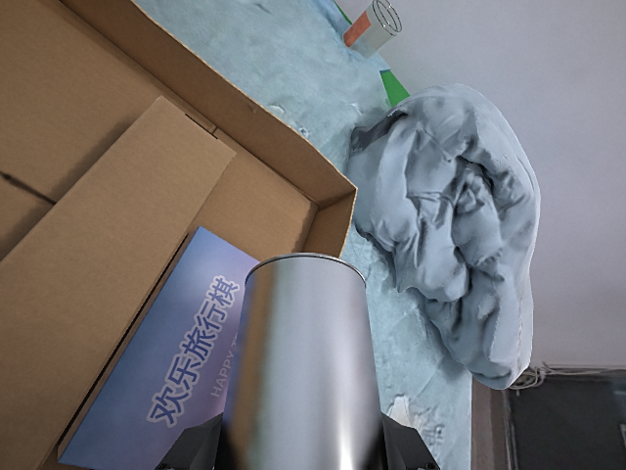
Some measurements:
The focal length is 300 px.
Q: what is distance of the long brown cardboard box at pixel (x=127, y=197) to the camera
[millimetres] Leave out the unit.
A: 219
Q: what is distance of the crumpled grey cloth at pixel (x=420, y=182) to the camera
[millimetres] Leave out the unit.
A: 453
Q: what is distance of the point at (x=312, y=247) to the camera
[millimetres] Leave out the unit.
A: 369
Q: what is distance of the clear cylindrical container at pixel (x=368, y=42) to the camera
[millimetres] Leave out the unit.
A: 620
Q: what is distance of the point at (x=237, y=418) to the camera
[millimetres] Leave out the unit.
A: 132
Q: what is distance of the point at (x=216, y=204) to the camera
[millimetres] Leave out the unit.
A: 328
